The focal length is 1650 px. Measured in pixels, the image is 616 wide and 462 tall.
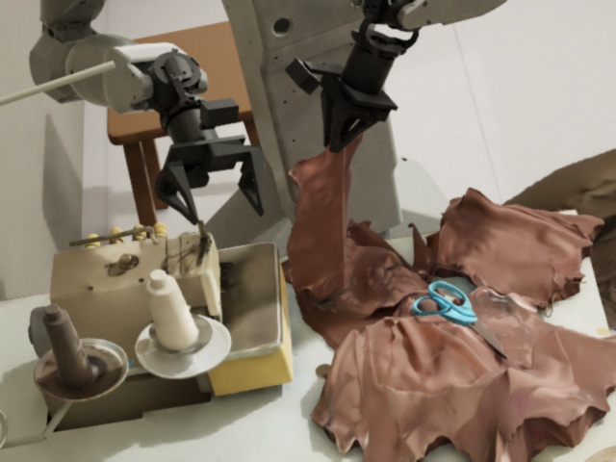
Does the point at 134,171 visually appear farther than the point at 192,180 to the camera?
Yes

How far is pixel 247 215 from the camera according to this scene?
299.8 cm

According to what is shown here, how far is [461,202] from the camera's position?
2.402 m

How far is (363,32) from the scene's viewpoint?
2.090 metres

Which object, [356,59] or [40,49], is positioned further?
[40,49]

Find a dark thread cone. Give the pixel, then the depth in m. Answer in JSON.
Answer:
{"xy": [74, 352], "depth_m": 1.975}

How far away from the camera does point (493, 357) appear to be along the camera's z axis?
7.088 feet

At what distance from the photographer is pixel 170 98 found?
2155 millimetres

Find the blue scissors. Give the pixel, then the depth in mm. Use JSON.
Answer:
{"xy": [468, 319], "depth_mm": 2222}

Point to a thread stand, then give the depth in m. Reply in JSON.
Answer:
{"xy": [165, 363], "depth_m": 2.033}

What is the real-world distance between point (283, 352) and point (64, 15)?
2.121 feet

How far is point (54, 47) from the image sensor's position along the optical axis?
2477 mm

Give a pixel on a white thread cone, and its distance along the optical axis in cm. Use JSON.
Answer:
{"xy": [171, 336], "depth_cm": 199.2}

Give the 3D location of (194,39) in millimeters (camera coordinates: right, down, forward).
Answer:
(-233, -394, 3403)

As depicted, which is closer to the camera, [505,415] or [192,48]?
[505,415]

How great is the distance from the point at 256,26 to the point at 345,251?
341 mm

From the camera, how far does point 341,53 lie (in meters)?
2.465

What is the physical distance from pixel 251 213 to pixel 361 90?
2.919ft

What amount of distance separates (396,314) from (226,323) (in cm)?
24.3

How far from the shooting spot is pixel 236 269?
7.509ft

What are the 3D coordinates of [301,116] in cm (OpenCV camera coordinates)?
(-1.0, -17.3, 251.0)
